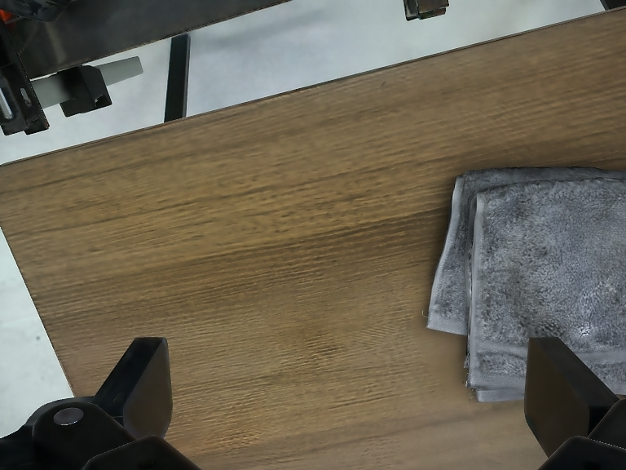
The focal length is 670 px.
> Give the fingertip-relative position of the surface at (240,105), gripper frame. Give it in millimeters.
Looks like 60 mm to the left, 54 mm up and 325 mm forward.
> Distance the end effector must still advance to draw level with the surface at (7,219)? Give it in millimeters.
352 mm forward.
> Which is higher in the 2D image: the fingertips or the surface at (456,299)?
The surface at (456,299) is higher in the 2D image.
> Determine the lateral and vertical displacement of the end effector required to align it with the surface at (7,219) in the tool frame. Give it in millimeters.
To center the surface at (7,219) on the tool axis, the gripper moves 247 mm to the left and 35 mm down.
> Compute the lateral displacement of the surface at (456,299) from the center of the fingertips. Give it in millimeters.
Probably 101 mm to the right.
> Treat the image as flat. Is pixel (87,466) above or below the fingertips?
In the image, pixel (87,466) is below the fingertips.
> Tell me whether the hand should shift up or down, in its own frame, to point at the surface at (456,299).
To aim directly at the surface at (456,299), the end effector must shift, in its own frame, down.
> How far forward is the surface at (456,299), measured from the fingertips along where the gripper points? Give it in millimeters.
That'd be 324 mm.
